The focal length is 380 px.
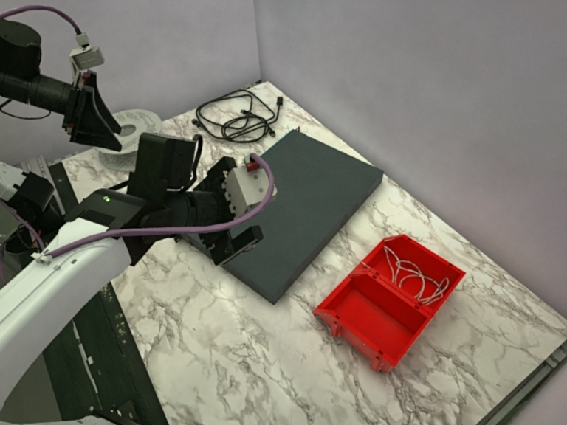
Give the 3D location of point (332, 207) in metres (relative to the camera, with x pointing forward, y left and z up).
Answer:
(0.891, -0.115, 0.011)

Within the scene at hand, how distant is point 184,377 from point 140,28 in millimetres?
909

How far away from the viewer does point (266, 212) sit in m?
0.889

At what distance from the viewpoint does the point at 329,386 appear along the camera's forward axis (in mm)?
679

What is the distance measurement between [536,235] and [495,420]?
0.337 m

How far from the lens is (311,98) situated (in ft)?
3.760

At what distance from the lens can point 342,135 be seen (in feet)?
3.610

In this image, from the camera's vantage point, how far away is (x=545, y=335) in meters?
0.722

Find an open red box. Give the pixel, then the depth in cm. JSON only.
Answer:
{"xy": [389, 322], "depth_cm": 74.7}

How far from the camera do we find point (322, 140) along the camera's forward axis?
111.5cm

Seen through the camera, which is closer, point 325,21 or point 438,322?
point 438,322

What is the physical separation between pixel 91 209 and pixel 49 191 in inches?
22.76

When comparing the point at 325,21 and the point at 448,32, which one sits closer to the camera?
the point at 448,32

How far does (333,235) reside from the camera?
0.877m

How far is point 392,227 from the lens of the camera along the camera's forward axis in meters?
0.900

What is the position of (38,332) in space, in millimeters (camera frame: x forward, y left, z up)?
(324, 208, -102)

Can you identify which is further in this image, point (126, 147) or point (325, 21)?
point (126, 147)

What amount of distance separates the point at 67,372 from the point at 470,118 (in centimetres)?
89.3

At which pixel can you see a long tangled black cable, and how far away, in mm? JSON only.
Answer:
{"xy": [279, 98], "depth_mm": 1243}
